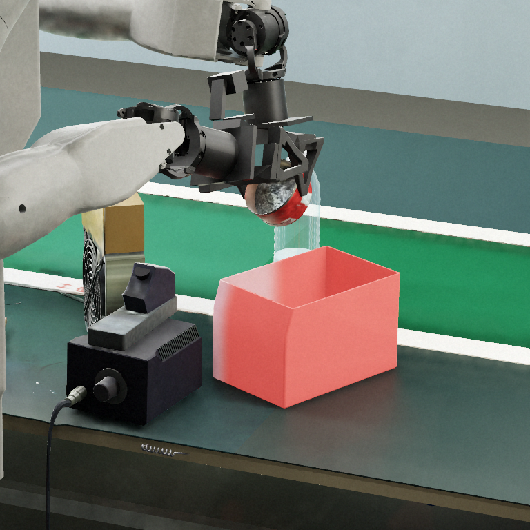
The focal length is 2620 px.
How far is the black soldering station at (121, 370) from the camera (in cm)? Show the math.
Actual size ≈ 18.1 cm
Edges: (67, 370), (201, 372)
Apparent size = √((201 - 67)² + (372 - 370)²) = 134 px
Distance from the camera = focal length · actual size / apparent size = 2620 · 18.1 / 134 = 353.9 cm
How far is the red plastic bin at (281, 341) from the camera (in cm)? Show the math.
Actual size ≈ 25.8 cm
Edges: (212, 356), (398, 297)
Apparent size = √((398 - 212)² + (356 - 297)²) = 195 px
Distance from the camera = focal length · actual size / apparent size = 2620 · 25.8 / 195 = 346.6 cm
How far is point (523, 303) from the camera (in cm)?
372.5
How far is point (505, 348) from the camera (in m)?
3.560
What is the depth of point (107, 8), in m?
3.448
